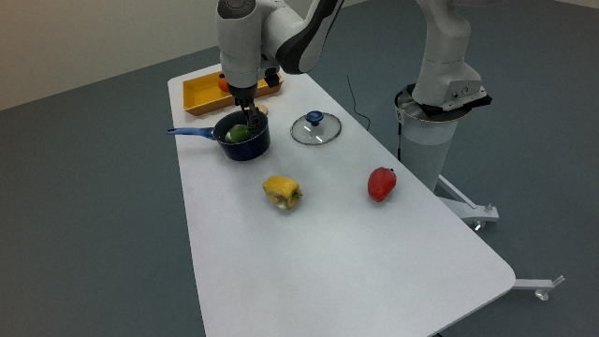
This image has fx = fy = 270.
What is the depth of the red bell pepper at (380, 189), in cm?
63.8
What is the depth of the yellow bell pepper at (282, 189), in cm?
70.8
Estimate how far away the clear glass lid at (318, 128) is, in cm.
90.7
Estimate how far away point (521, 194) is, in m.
1.480
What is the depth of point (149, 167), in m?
2.102
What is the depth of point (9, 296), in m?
1.495
